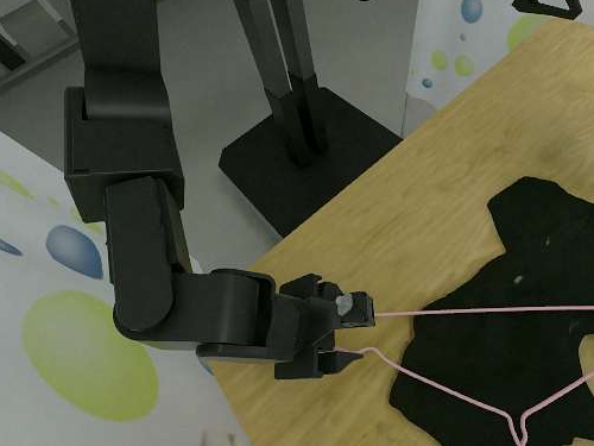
Input: Which is the more distant of pixel (x=322, y=175) and the pink wire hanger @ (x=487, y=309)?
Output: My answer is pixel (x=322, y=175).
Input: Which is the more distant of pixel (x=237, y=301) and pixel (x=576, y=270)?
Output: My answer is pixel (x=576, y=270).
Input: Which is the more distant of pixel (x=265, y=24) and pixel (x=153, y=83)?
Output: My answer is pixel (x=265, y=24).
Input: In this photo, does pixel (x=377, y=77) lie less than 90 cm from the point the shot was taken from?
Output: no
Input: does the camera sit more than 70 cm from pixel (x=396, y=111)
Output: yes
Input: How far apart are pixel (x=396, y=111) and the pink wire hanger @ (x=487, y=309) in real space, point to point?
Output: It comes to 139.2 cm.
